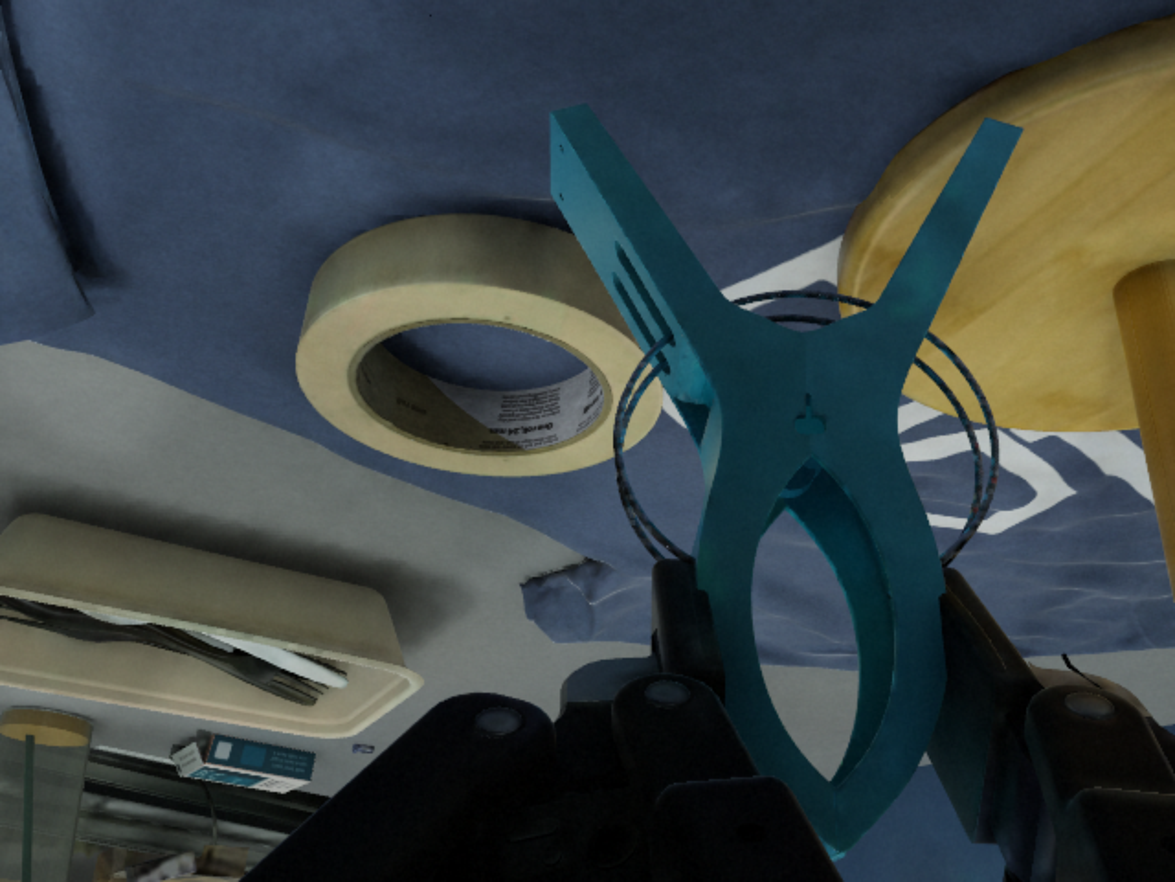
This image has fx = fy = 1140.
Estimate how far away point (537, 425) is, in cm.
38.5
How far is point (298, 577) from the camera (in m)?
0.558
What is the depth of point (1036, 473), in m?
0.427
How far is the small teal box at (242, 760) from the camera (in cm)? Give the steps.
Real size ≈ 11.7 cm
Opposite edges: (170, 749), (311, 772)
Size in pixels = sqrt((311 - 170)^2 + (772 - 749)^2) = 143 px
Distance from the camera = focal length * real size / size in pixels = 1140 * 11.7 / 143 = 93.3 cm
